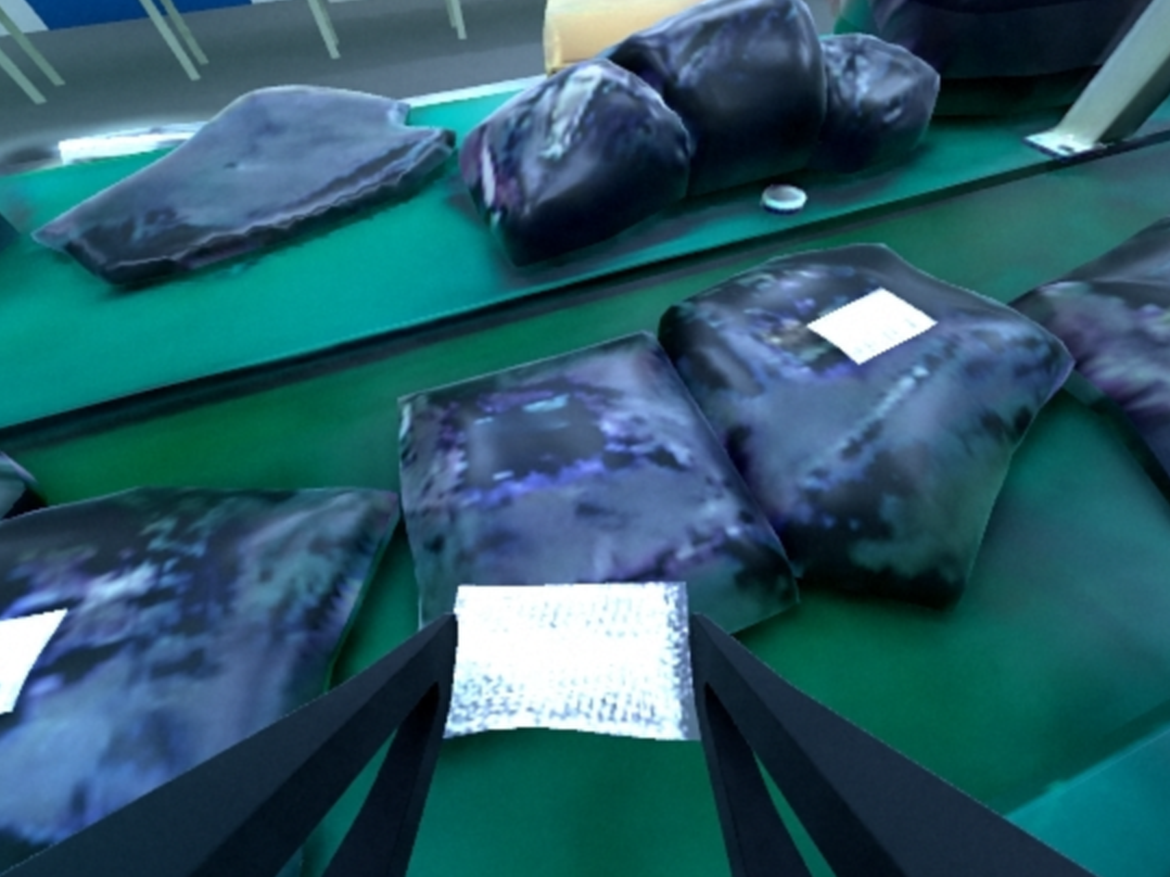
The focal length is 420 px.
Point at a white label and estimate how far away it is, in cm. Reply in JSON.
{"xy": [550, 658], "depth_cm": 10.0}
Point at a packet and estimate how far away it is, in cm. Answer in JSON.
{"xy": [799, 435], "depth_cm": 18.8}
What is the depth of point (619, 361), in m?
0.215
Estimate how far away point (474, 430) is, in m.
0.192
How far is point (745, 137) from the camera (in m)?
0.301
